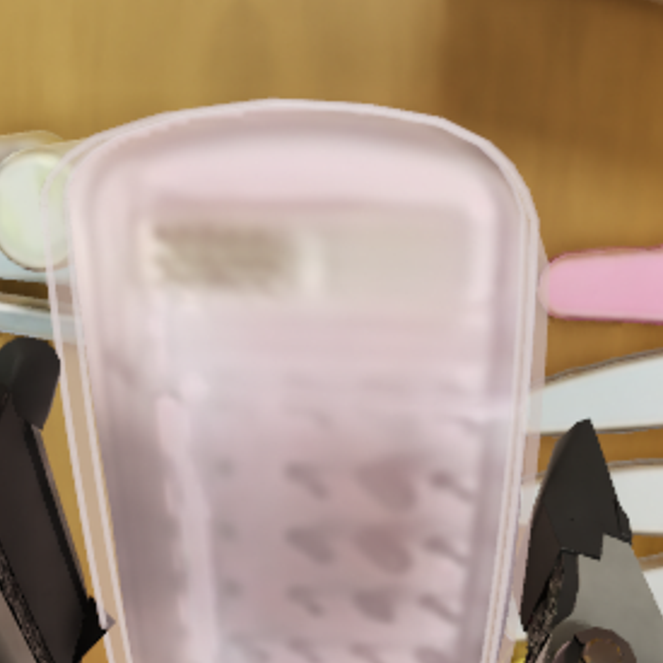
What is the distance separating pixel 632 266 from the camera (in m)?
0.230

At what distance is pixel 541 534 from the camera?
10.6 cm

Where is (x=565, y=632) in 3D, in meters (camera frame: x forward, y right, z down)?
(0.087, 0.031, 0.038)

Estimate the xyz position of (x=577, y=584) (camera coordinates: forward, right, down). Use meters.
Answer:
(0.094, 0.034, 0.034)

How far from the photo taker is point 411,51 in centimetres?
22.4

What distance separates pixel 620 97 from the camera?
0.219 metres

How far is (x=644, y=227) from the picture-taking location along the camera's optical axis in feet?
0.757

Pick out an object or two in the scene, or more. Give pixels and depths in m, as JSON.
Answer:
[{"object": "pink plastic case", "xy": [324, 300], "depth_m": 0.096}]

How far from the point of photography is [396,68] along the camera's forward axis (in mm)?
226

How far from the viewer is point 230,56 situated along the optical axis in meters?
0.231

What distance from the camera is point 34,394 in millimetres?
95
